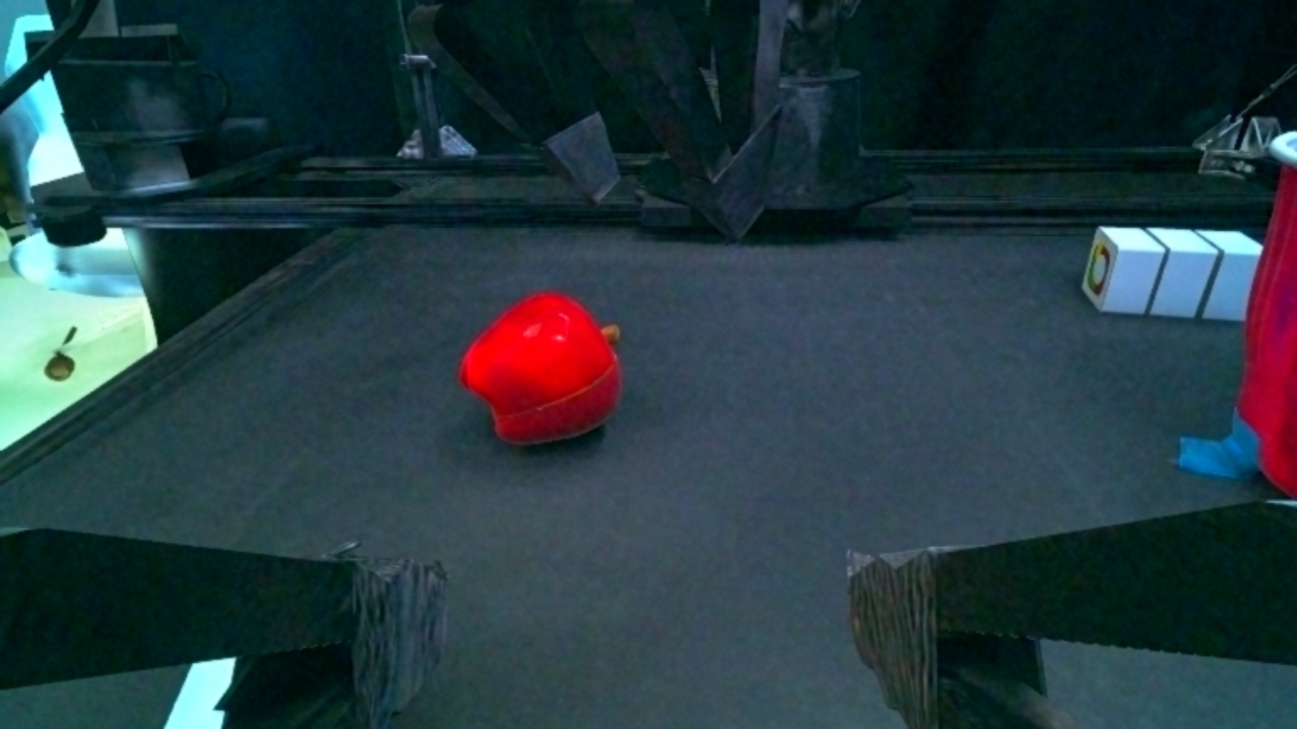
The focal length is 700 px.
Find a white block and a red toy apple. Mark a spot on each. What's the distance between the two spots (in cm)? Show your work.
White block: pixel (1125, 291), depth ≈ 36.3 cm
Red toy apple: pixel (554, 350), depth ≈ 24.6 cm
Offset across the image ≈ 28.2 cm
Depth offset = 36.3 − 24.6 = 11.7 cm
Straight-line distance = √(offset across the image² + depth offset²) = √(28.2² + 11.7²) = 30.5 cm
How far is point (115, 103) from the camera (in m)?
0.56
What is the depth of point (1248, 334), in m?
0.24
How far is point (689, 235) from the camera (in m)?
0.51
